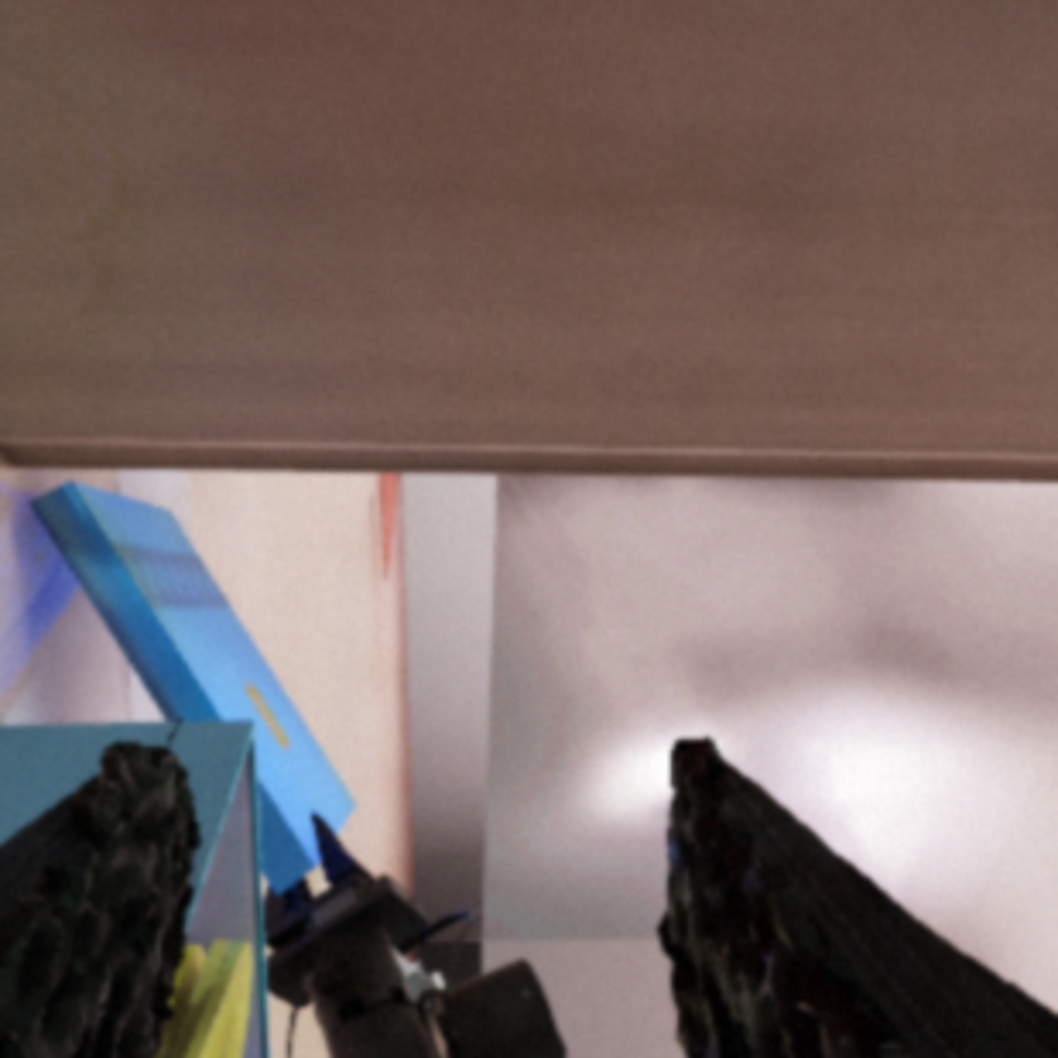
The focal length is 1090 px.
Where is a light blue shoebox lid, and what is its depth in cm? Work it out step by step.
Position in the image: (220, 672)
Edges: (85, 483), (321, 857)
Apparent span = √((321 − 85)² + (857 − 483)²) = 442 px
Actual span ≈ 29.4 cm
Distance = focal length × actual span ÷ apparent span = 1090 × 29.4 ÷ 442 = 72.5 cm
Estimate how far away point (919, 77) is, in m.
0.515
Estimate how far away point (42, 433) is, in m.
0.618
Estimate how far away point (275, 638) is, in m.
1.630
